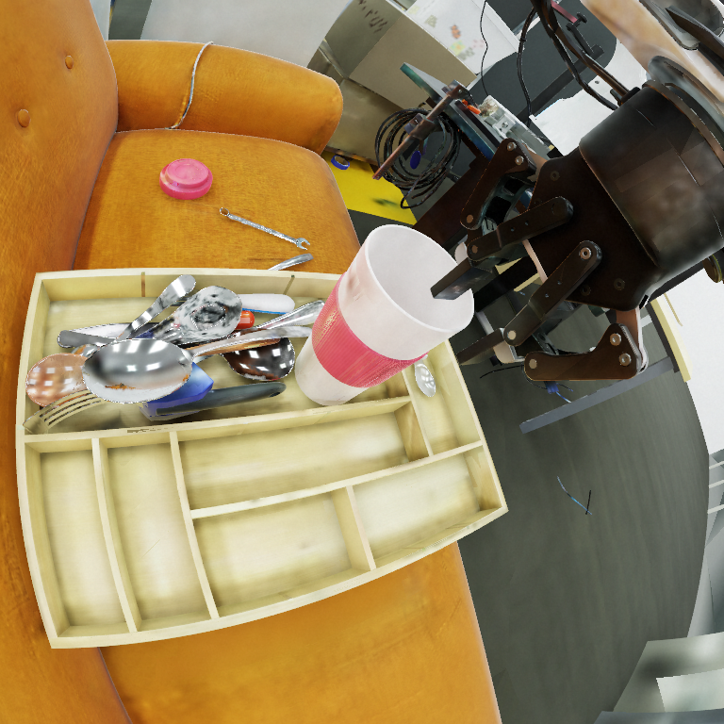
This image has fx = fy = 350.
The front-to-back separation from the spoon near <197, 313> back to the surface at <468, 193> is 30.2 cm.
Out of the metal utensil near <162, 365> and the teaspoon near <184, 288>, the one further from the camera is the teaspoon.
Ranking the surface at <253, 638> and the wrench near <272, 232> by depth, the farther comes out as the wrench near <272, 232>.
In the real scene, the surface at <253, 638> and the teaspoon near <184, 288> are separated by 37.3 cm, point to point.
